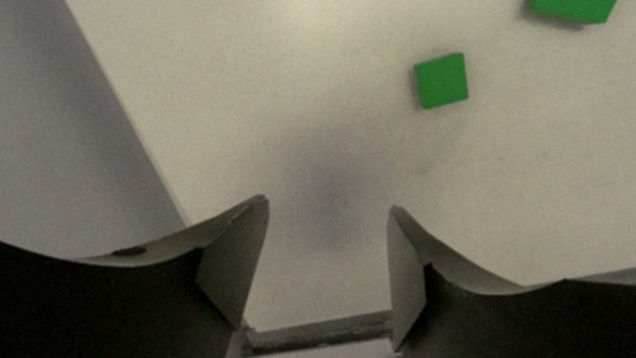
Input: How wide is the small green toy brick at 446,85 where the fingers would close on it? (in cm)
Output: 3.4
